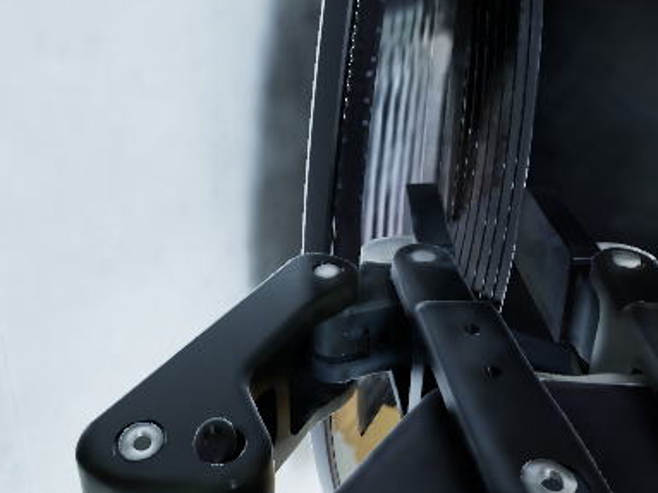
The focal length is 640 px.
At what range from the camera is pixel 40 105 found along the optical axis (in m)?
0.130

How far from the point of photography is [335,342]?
11.7 centimetres

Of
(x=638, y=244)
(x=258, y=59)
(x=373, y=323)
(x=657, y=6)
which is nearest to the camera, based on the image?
(x=373, y=323)

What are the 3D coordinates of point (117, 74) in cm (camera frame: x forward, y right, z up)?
(14.5, -4.9, 4.0)

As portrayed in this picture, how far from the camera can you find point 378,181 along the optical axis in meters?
0.207

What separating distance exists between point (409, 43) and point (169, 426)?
0.506 feet

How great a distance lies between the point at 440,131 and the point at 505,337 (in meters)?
0.152

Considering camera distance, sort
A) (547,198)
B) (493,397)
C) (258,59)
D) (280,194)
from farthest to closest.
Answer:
(280,194)
(258,59)
(547,198)
(493,397)

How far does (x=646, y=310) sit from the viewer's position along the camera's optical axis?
3.87 inches

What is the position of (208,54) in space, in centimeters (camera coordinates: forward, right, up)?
(17.0, -3.3, 5.2)

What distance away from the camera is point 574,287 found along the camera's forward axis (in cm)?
13.2

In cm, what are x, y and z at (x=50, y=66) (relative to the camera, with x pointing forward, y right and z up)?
(12.9, -5.8, 3.7)

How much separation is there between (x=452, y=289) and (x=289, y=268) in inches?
1.14

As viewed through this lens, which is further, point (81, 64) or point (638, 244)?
point (638, 244)

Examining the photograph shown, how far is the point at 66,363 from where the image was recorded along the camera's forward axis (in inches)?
6.21

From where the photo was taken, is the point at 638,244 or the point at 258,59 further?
the point at 638,244

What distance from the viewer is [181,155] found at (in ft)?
0.564

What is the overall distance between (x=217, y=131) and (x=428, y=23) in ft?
0.271

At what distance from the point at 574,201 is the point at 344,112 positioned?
18.2 centimetres

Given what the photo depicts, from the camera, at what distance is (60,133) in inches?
5.36

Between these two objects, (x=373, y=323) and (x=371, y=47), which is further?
(x=371, y=47)

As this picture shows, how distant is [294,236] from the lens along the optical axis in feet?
0.787

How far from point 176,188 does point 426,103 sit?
0.102m
